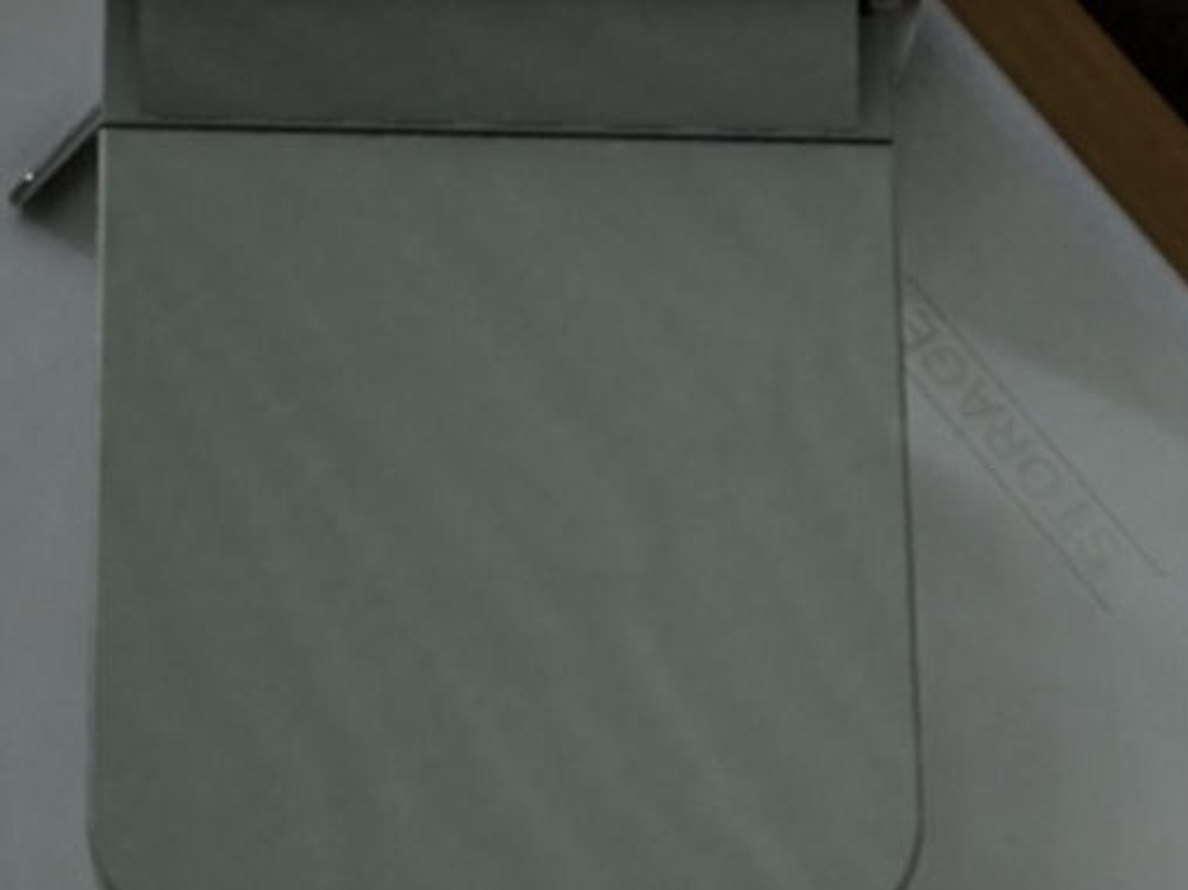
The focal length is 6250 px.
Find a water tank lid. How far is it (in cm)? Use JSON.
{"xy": [479, 699], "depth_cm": 83.3}
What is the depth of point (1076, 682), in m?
1.178
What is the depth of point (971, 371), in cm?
120.4
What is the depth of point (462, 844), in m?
0.824
